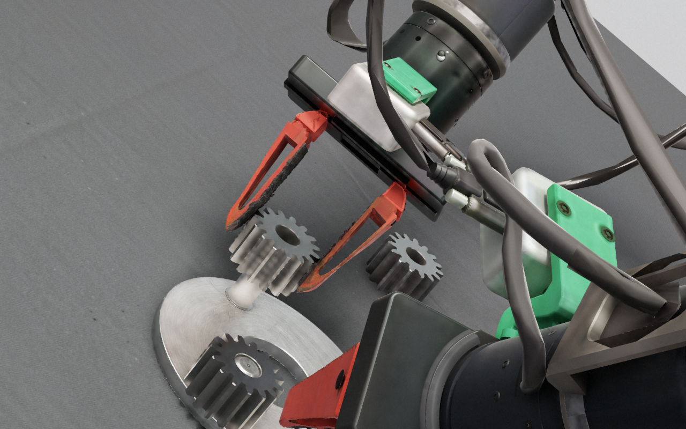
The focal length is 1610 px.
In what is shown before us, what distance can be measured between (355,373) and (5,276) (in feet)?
1.023

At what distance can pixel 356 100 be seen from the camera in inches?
30.52

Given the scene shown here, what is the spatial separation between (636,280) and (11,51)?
0.591 meters

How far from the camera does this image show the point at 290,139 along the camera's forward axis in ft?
2.784

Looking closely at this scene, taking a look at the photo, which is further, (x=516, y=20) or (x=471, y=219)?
(x=471, y=219)

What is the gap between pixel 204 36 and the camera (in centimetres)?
111.6

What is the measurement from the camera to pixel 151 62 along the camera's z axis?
1037mm

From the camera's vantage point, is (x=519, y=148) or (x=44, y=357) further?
(x=519, y=148)

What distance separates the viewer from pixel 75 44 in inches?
39.05

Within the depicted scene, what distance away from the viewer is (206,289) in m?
0.856

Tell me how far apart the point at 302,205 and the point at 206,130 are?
0.077 m

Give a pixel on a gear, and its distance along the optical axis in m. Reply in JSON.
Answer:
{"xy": [236, 394], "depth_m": 0.767}

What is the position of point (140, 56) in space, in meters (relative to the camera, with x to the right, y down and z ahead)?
(-0.130, -0.101, 1.033)

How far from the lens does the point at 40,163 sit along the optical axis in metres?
0.866

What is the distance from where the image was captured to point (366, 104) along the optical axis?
774mm

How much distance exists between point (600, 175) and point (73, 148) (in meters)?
0.295

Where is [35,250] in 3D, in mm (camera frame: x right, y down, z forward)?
(-154, 18, 802)

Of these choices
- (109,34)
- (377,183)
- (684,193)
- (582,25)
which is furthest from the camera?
(377,183)
